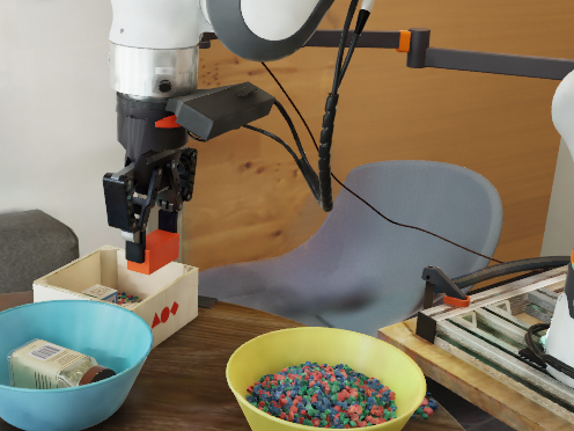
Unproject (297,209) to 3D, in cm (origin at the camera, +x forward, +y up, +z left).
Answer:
(289.4, 2.1, -3.7)

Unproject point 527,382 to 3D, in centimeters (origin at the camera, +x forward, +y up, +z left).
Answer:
(112.8, -22.3, -32.0)

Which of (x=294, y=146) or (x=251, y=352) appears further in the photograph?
(x=294, y=146)

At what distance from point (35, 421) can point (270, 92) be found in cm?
203.8

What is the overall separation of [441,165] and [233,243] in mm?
757

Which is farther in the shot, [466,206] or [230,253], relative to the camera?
[230,253]

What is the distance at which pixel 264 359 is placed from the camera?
80.0 cm

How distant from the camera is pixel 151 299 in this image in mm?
880

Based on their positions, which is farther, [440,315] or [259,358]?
[440,315]

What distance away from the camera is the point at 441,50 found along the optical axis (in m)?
1.573

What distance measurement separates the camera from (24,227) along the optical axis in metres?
1.975

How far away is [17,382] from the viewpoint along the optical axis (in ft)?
2.587

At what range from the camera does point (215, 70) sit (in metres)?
2.522

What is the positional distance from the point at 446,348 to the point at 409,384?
1.574 ft

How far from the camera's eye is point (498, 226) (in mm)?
2197

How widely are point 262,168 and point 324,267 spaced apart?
43.1 centimetres

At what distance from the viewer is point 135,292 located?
39.73 inches
